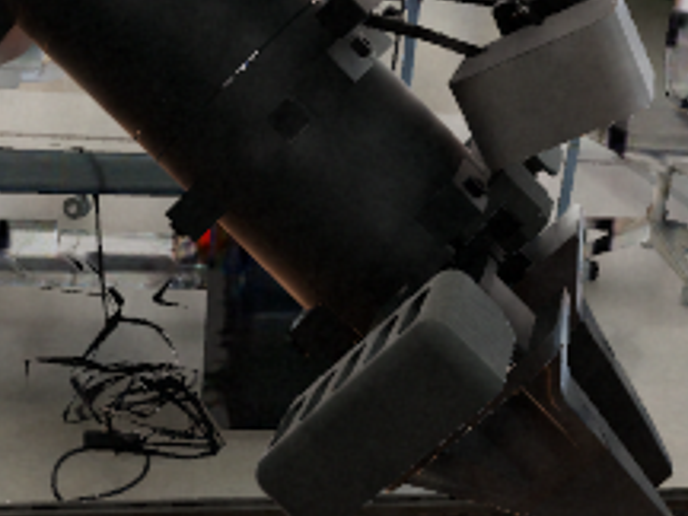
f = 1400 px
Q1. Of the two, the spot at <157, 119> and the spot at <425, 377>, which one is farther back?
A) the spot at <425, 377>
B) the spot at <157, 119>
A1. B

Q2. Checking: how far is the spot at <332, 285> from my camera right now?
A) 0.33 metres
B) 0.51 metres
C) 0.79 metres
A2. A

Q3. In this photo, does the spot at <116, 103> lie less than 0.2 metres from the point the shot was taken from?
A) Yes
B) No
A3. B

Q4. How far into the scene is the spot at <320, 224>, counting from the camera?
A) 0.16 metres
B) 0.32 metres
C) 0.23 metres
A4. B

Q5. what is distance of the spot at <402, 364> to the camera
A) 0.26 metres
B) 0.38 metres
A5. A

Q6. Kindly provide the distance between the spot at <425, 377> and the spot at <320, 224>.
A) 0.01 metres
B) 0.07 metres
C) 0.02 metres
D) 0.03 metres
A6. B

